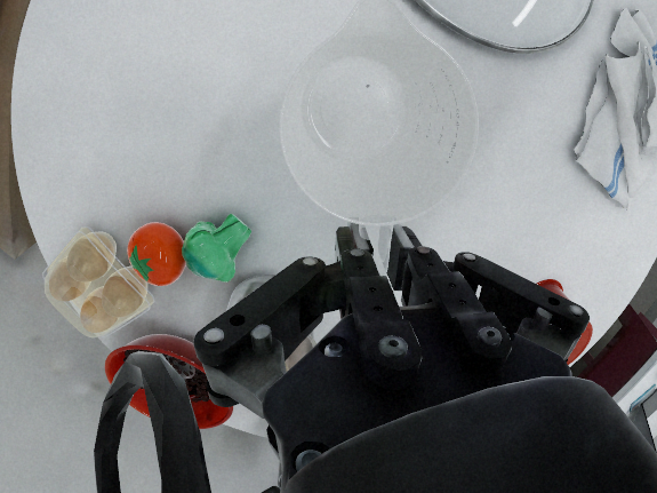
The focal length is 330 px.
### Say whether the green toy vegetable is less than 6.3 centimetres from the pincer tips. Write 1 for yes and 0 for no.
0

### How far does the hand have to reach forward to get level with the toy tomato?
Something like 8.3 centimetres.

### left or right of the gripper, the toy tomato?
Left, no doubt.

